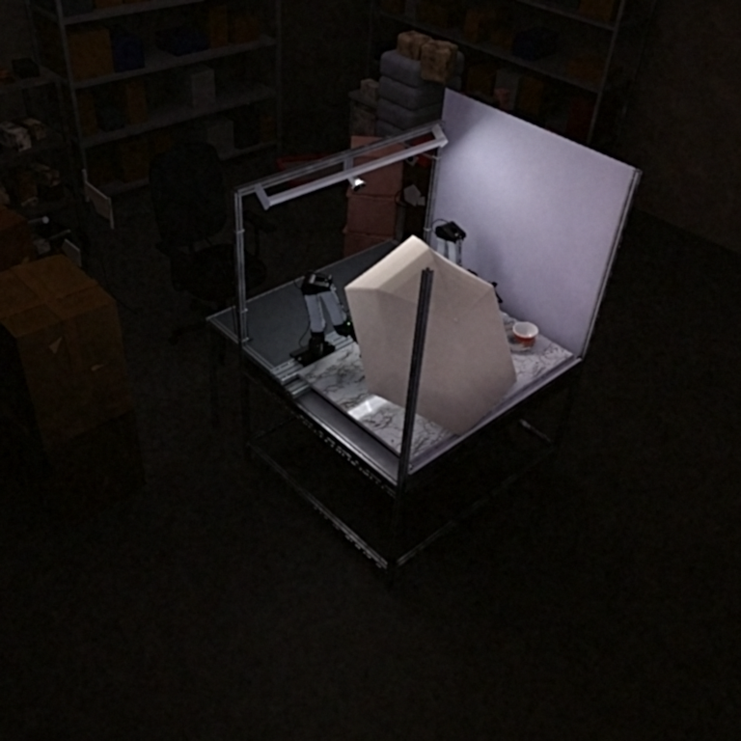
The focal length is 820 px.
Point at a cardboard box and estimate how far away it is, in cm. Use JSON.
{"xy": [70, 323], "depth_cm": 322.6}
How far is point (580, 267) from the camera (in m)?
3.693
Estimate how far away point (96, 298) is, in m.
3.323
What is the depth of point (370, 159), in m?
4.742
